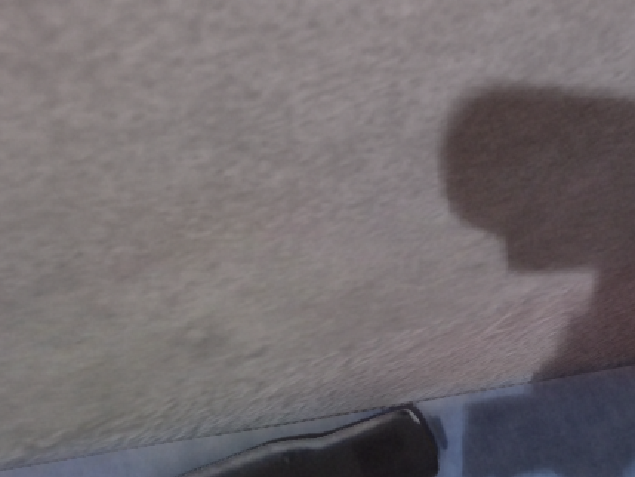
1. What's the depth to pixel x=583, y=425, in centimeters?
The camera is 42.5 centimeters from pixel x=583, y=425.
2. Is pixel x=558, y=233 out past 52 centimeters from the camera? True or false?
False.
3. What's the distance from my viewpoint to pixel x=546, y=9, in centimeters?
17.9 centimeters from the camera.
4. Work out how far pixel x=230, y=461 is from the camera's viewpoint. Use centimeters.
33.8 centimeters.
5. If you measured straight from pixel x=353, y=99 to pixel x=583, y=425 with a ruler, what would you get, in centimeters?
That's roughly 29.6 centimeters.
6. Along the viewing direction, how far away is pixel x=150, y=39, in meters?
Pixel x=150, y=39 sits about 0.156 meters away.
